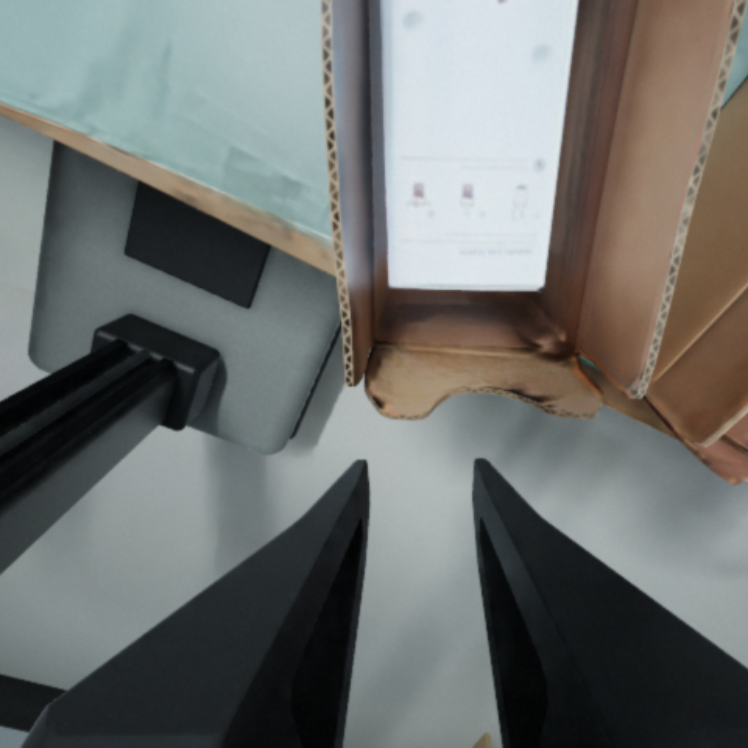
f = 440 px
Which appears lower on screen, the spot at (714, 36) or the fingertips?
The fingertips.
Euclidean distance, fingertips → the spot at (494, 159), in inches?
About 5.2 in.
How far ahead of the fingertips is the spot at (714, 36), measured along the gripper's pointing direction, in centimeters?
About 6.6 cm.
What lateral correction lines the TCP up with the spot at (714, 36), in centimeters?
Right by 8.3 cm.
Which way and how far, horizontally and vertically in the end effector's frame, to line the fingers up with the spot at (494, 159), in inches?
Right by 1.2 in / up by 2.8 in.
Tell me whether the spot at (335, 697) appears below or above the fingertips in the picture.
Below.
